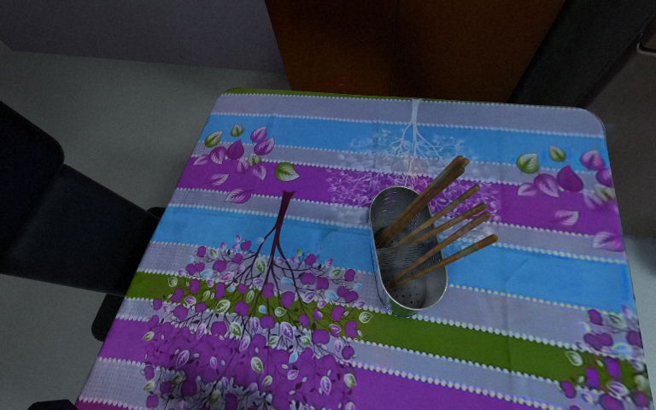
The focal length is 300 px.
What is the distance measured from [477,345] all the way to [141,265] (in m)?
0.566

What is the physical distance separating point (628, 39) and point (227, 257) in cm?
90.2

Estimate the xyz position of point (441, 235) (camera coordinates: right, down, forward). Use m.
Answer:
(0.185, 0.050, 0.489)

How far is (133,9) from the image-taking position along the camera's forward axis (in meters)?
1.539

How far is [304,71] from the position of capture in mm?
1138

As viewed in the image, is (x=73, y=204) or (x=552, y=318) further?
(x=73, y=204)

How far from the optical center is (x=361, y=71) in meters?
1.074

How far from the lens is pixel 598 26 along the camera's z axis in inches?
29.07

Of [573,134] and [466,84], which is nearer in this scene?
[573,134]

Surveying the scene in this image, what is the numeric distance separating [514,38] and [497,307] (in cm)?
79.6

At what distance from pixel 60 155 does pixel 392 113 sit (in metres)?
0.568

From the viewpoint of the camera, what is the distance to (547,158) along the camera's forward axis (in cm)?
52.1

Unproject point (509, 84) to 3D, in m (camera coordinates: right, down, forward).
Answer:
(0.596, -0.394, 0.982)

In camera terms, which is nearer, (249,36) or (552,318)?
(552,318)

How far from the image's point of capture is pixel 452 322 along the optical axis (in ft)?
1.423

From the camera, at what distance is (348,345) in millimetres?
440

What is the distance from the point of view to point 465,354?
41.5 centimetres
